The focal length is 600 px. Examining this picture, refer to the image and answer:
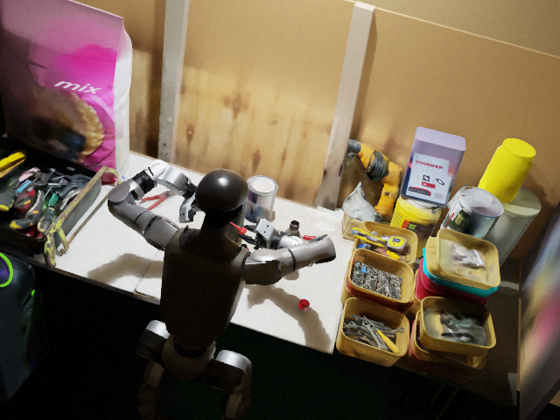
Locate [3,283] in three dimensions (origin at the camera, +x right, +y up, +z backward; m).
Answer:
(-0.776, -0.207, -1.683)

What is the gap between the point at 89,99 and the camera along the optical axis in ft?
6.054

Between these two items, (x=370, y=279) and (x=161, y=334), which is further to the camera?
(x=370, y=279)

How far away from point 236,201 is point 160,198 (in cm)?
78.1

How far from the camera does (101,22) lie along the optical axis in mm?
1769

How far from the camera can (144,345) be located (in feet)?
5.655

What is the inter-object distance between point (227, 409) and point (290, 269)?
69.7 cm

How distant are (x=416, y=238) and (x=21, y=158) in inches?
53.11

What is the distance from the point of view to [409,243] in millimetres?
2070

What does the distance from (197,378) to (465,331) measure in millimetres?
781

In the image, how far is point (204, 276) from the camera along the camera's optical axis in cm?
147.0

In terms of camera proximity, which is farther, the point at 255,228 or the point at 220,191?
the point at 255,228

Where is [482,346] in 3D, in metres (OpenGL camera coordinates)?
(0.563, -0.378, -1.668)

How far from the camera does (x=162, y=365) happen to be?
1701mm

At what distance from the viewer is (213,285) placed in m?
1.474

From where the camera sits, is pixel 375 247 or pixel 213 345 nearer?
pixel 213 345

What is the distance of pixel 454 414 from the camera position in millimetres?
2258

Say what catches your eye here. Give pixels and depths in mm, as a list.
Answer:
- thinner can (426, 161): 1950 mm
